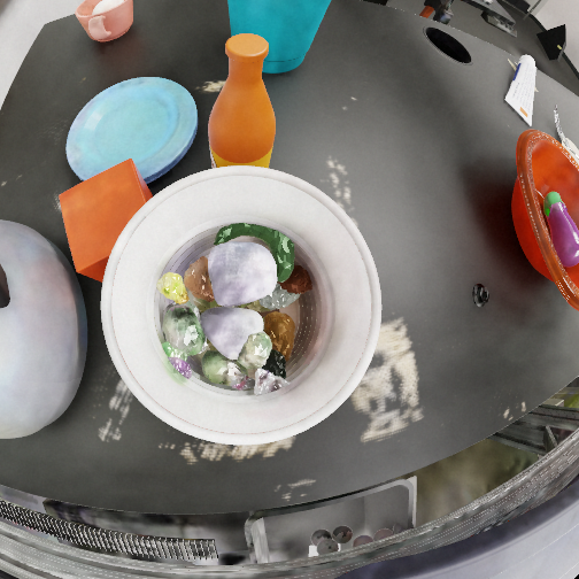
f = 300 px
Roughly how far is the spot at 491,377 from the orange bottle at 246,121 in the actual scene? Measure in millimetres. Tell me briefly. roughly 245 mm
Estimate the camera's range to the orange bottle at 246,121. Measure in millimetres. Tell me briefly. 108 mm or so.
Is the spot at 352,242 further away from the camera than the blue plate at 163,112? No.
